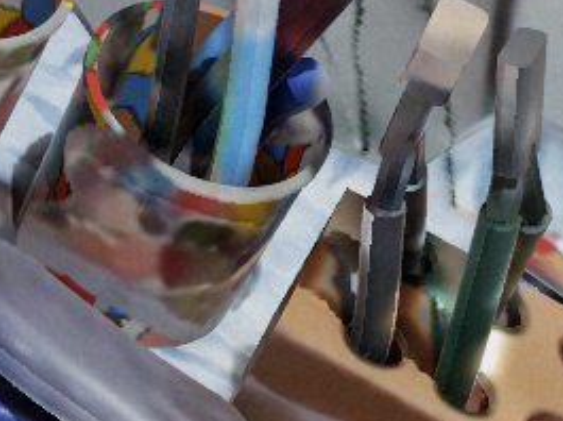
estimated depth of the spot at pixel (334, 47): 1.49 m
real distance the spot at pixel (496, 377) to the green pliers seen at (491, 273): 0.07 m
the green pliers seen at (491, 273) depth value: 1.23 m
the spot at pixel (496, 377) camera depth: 1.29 m
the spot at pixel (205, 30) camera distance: 1.35 m
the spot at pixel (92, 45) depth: 1.31 m
